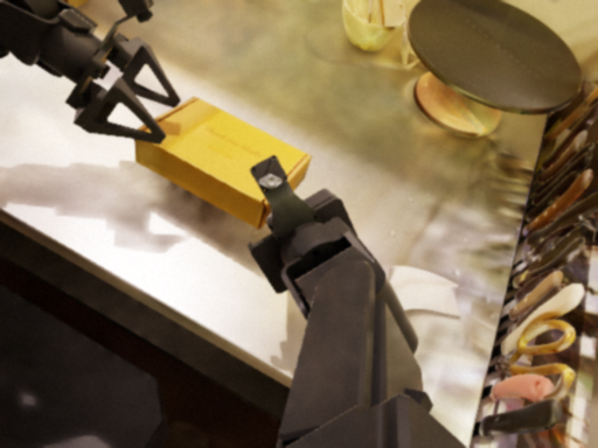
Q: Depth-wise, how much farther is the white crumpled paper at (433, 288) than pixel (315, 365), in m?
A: 0.366 m
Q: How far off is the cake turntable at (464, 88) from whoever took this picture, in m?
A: 0.652 m
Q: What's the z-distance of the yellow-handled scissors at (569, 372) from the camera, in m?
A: 0.422 m
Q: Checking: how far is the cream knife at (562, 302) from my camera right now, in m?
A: 0.494 m
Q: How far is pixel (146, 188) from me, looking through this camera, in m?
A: 0.615 m
